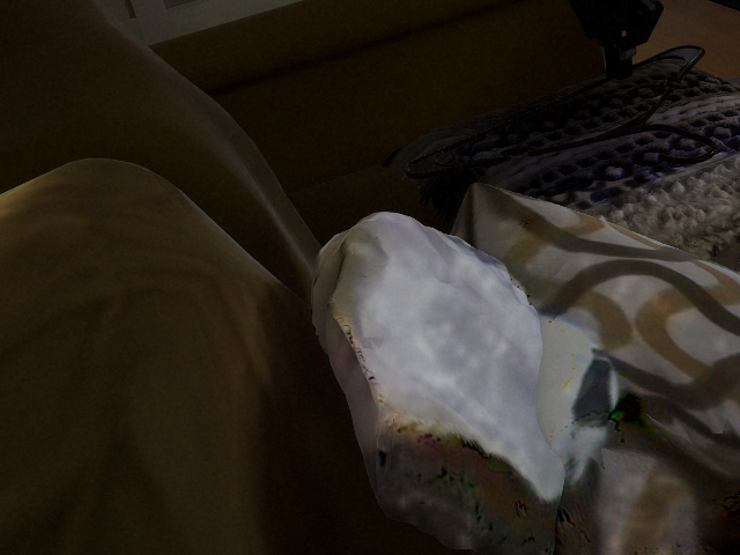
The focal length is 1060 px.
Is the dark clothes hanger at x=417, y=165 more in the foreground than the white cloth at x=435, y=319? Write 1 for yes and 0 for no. 0
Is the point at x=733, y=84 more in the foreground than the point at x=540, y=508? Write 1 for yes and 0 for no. 0
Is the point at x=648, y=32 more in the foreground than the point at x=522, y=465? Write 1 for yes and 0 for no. 0
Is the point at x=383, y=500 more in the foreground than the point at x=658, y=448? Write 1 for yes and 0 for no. 1
